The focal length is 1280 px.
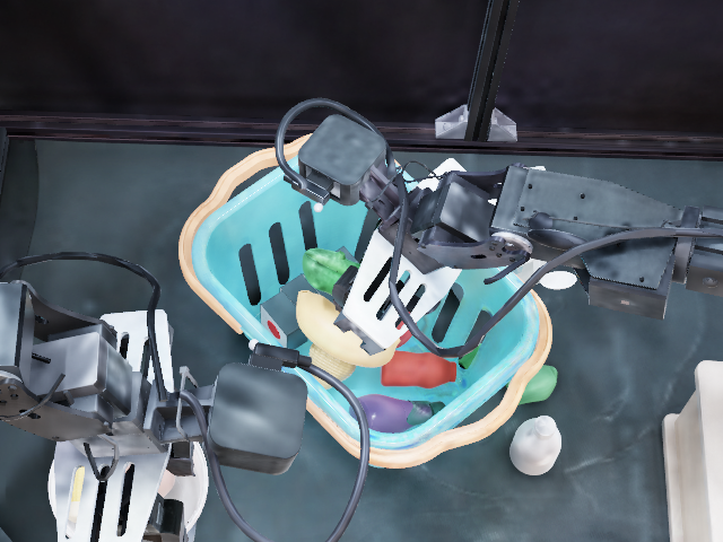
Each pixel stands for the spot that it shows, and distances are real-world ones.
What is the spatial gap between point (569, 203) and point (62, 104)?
22.41 inches

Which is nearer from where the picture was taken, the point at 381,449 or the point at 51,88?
the point at 381,449

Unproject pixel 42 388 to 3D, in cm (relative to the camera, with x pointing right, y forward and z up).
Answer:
(-15.4, 62.0, -5.7)

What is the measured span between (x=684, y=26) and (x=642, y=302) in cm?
40.2

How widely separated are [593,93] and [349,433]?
0.425 meters

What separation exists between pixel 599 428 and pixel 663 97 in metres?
0.310

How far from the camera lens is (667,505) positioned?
1.017 m

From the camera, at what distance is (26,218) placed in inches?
43.99

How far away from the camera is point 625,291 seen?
74.1 cm

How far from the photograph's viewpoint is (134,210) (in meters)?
1.127

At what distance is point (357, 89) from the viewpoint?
1.136 meters

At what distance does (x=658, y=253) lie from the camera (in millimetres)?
743

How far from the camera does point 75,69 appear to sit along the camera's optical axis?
1.110 meters

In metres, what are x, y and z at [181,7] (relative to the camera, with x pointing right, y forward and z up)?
(-0.146, 1.042, 0.214)

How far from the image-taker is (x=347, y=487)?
39.76 inches

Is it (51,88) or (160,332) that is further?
(51,88)

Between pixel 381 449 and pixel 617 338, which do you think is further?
pixel 617 338
